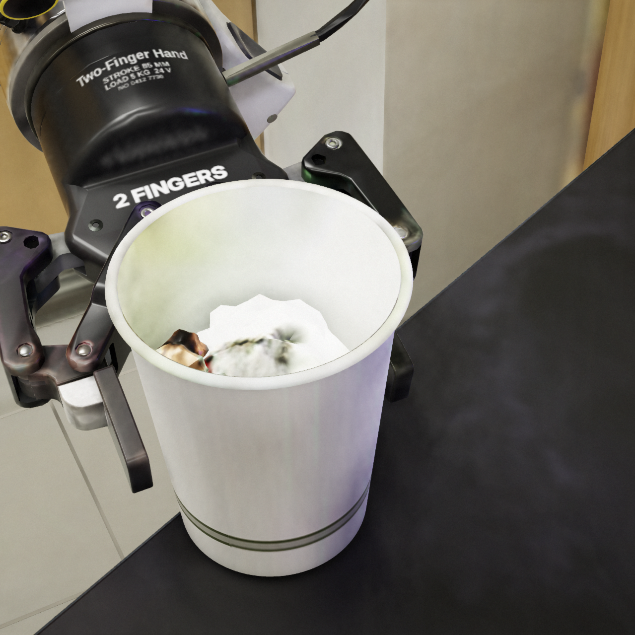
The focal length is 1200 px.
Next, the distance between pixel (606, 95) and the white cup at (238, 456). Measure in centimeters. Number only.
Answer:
98.0
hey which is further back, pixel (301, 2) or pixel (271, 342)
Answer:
pixel (301, 2)
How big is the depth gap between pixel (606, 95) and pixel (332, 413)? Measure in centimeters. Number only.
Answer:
89.3
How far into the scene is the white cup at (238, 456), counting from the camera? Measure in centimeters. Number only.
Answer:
34.3
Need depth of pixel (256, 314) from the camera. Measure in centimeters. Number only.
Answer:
37.6
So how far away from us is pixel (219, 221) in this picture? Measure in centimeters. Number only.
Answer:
37.9
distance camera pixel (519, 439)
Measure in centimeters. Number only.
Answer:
43.7
